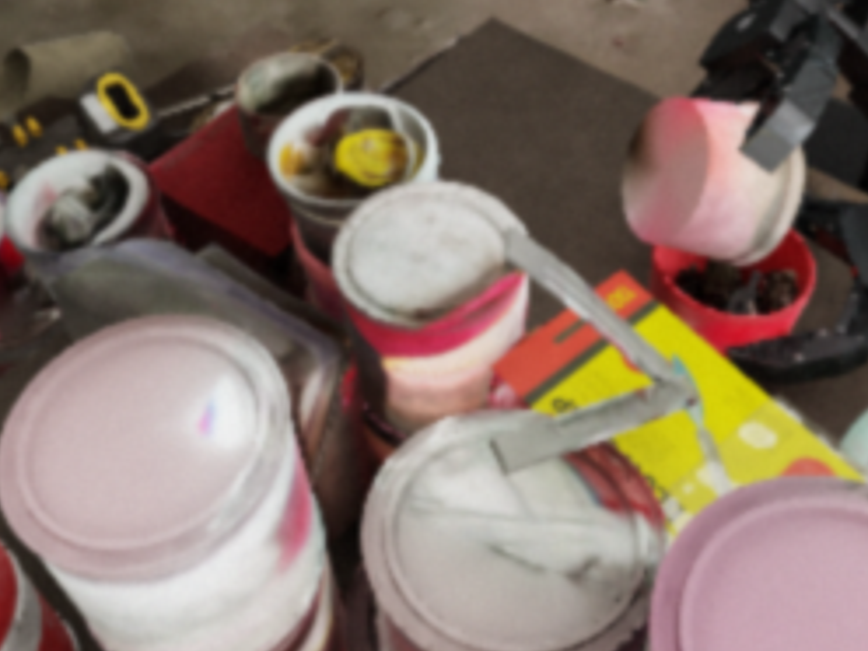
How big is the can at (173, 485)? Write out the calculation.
Actual span ≈ 14.8 cm
Edge pixels: (70, 348), (286, 634)
Apparent span = √((286 - 70)² + (634 - 348)²) = 358 px
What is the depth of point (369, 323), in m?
0.513
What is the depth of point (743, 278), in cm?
77.4
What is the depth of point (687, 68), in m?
2.000
